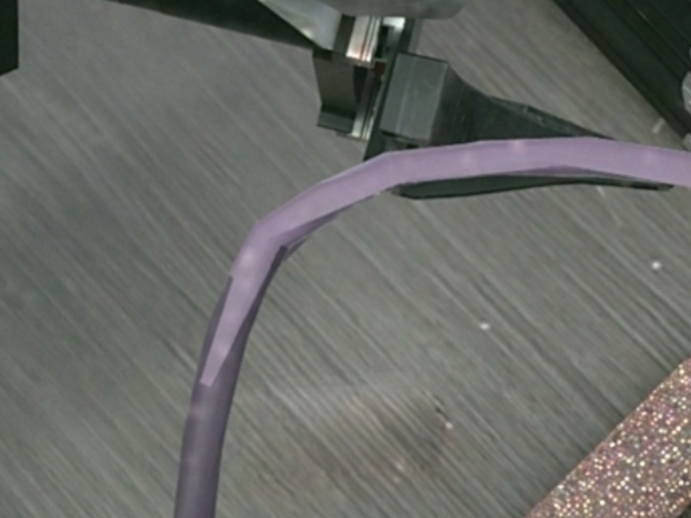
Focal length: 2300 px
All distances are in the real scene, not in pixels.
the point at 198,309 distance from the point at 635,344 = 17.3 cm.
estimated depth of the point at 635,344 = 89.0 cm.
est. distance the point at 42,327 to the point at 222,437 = 56.4 cm.
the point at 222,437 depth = 36.1 cm.
